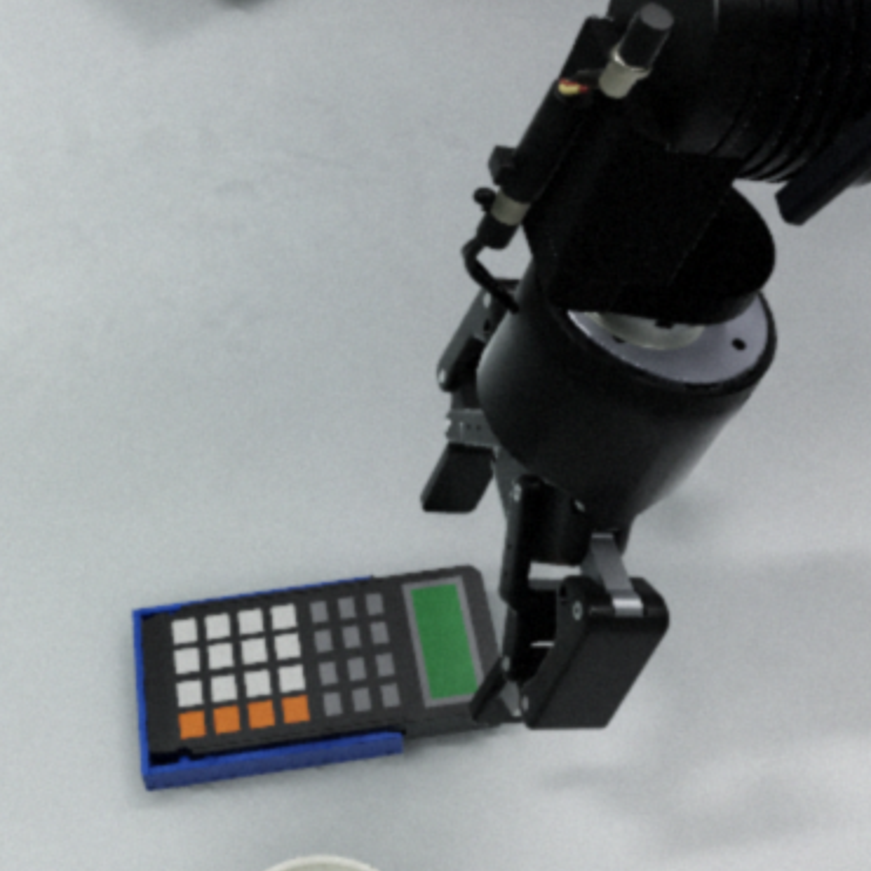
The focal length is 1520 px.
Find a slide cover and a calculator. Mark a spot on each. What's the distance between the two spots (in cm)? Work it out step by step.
Slide cover: pixel (318, 754), depth ≈ 56.7 cm
Calculator: pixel (210, 705), depth ≈ 57.3 cm
Offset across the image ≈ 4.4 cm
Depth offset = 57.3 - 56.7 = 0.6 cm
Straight-line distance = √(offset across the image² + depth offset²) = √(4.4² + 0.6²) = 4.4 cm
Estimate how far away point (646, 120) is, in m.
0.356
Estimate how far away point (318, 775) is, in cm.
57.3
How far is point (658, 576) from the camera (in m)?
0.622
